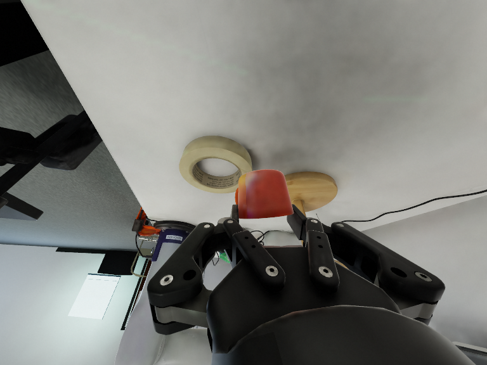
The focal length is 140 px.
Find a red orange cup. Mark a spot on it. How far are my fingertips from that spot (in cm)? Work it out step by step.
Where the fingertips would meet: at (263, 211), depth ≈ 16.9 cm
Red orange cup: at (260, 193), depth ≈ 12.9 cm
Ahead = object depth - fingertip depth = 12.9 - 16.9 = -4.0 cm
Right of the fingertips ≈ -0.7 cm
Down from the fingertips ≈ -2.3 cm
Straight-line distance = sqrt(ahead^2 + right^2 + down^2) = sqrt((-4.0)^2 + (-0.7)^2 + (-2.3)^2) = 4.7 cm
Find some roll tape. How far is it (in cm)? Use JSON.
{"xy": [207, 147], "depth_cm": 18.2}
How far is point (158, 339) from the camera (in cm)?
34.7
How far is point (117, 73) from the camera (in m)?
0.141
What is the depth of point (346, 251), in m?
0.118
